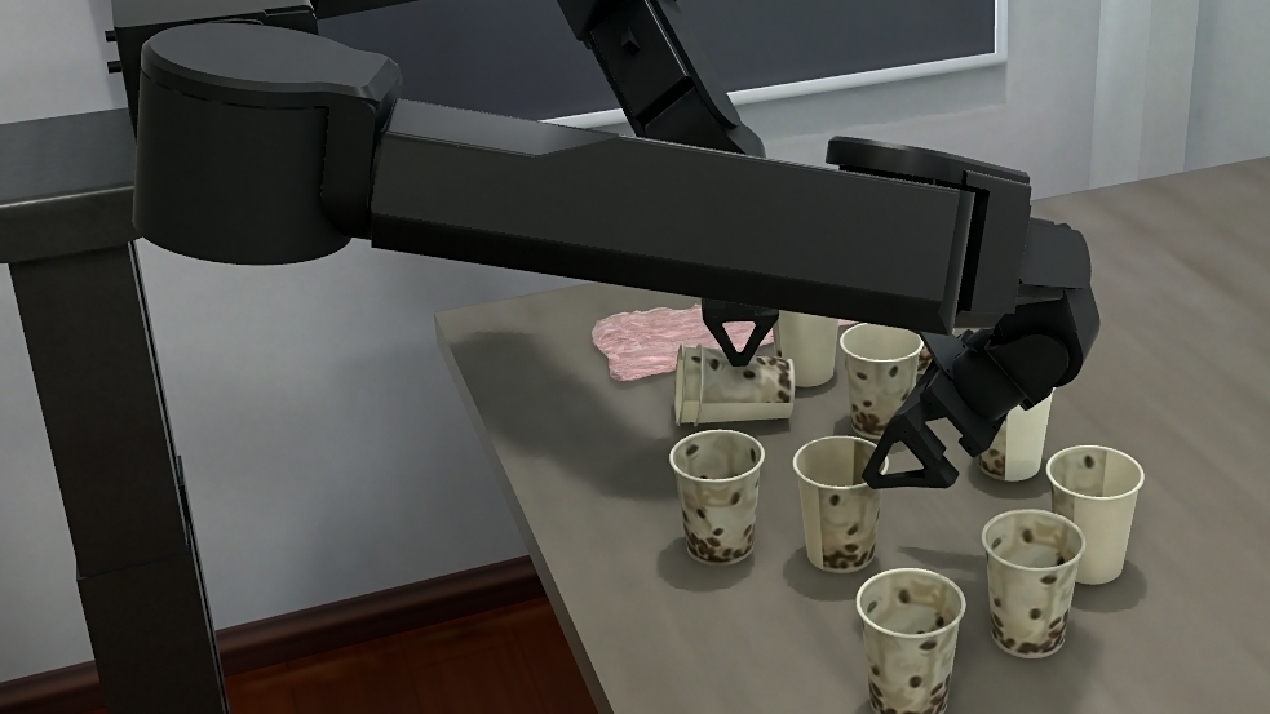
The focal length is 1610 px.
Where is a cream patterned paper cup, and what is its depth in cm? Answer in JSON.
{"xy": [919, 677], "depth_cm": 113.4}
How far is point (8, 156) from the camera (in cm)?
105.3
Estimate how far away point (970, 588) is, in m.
1.306
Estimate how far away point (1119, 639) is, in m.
1.246
